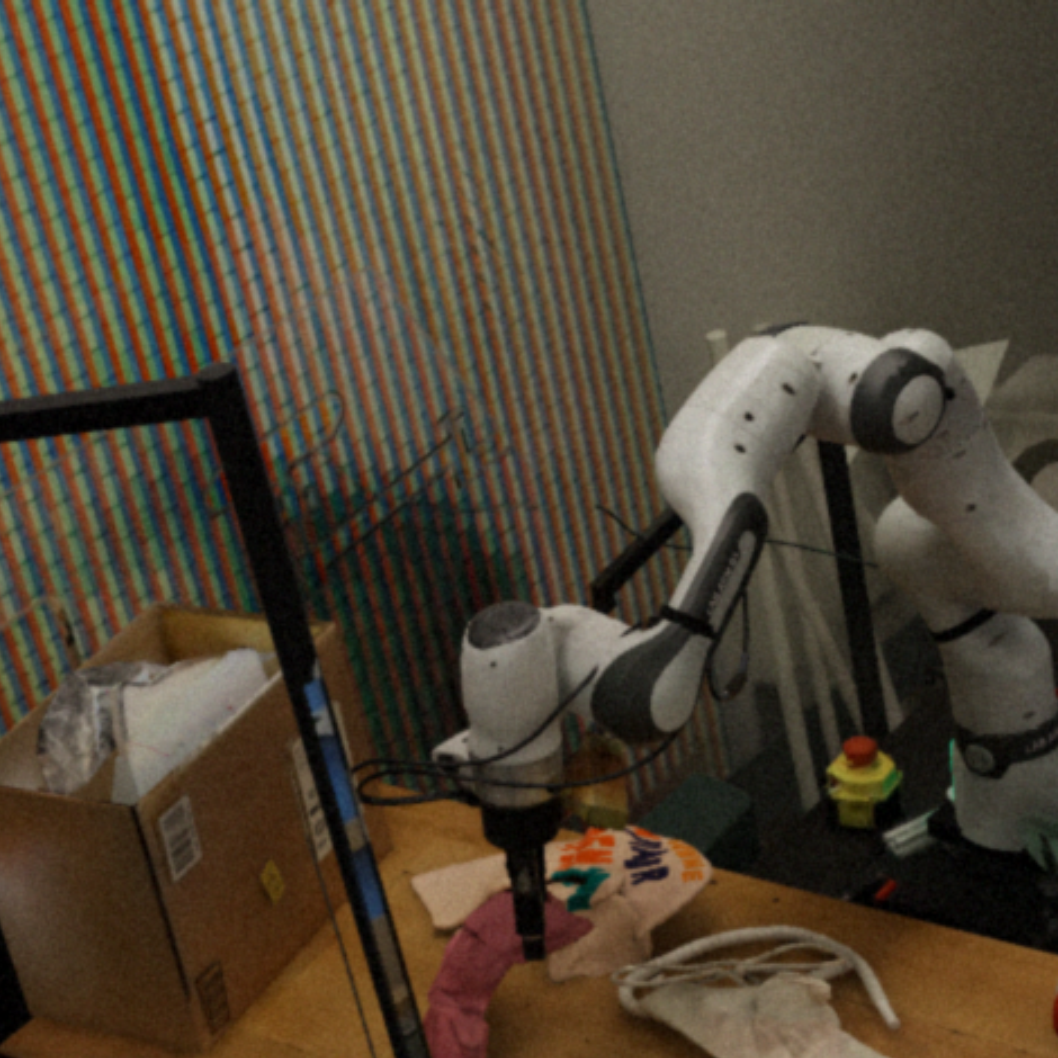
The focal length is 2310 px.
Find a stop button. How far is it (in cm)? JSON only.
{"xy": [872, 807], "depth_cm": 270.7}
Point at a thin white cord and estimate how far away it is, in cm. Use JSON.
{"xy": [741, 969], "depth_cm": 227.6}
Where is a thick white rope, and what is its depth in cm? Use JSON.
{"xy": [766, 935], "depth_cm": 238.2}
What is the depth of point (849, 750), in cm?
272.8
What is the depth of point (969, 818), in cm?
259.3
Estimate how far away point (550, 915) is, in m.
2.281
